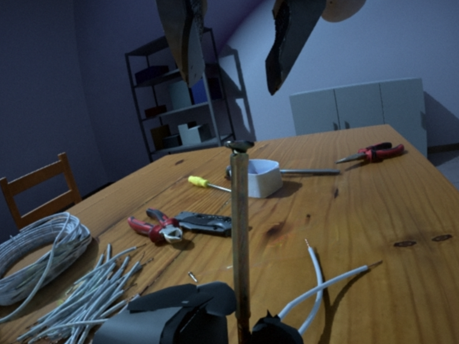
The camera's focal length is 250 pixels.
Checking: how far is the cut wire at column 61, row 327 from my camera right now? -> Its depth is about 14.7 cm.
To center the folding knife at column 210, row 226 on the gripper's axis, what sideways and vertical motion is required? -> It's 6.3 cm to the left and 2.8 cm down.
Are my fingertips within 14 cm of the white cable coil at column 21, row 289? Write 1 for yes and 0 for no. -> 0
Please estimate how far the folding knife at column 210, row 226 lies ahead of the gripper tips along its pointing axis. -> Around 25.2 cm to go.
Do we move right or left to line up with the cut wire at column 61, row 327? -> left
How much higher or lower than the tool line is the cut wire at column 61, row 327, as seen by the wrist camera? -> Target offset 10.0 cm down.
